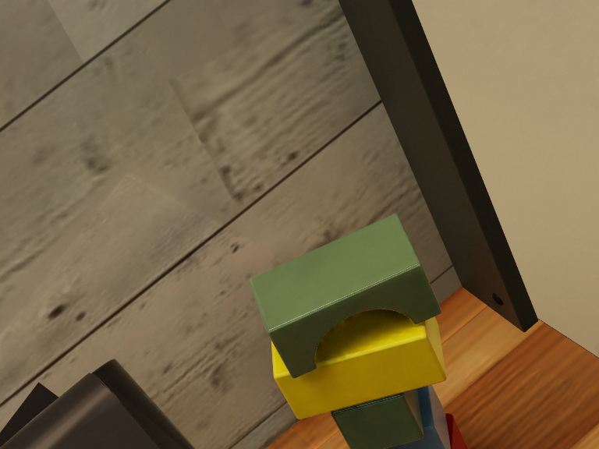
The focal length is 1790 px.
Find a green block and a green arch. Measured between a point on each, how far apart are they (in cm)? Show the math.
Green block: pixel (403, 420), depth ~ 69.1 cm
Green arch: pixel (374, 261), depth ~ 65.0 cm
Difference across the image ~ 6.4 cm
Depth difference = 69.1 - 65.0 = 4.1 cm
Distance = sqrt(difference across the image**2 + depth difference**2) = sqrt(6.4**2 + 4.1**2) = 7.6 cm
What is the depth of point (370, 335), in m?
0.668
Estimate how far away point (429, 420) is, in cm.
70.5
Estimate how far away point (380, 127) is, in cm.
75.2
